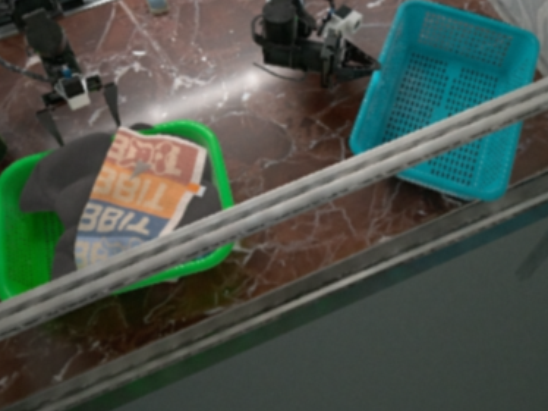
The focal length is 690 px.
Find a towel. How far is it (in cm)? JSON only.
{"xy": [145, 206], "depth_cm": 110.8}
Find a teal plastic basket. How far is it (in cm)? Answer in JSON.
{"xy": [515, 55], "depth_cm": 128.6}
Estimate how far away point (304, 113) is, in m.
1.30
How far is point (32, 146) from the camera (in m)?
1.28
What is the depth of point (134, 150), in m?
1.15
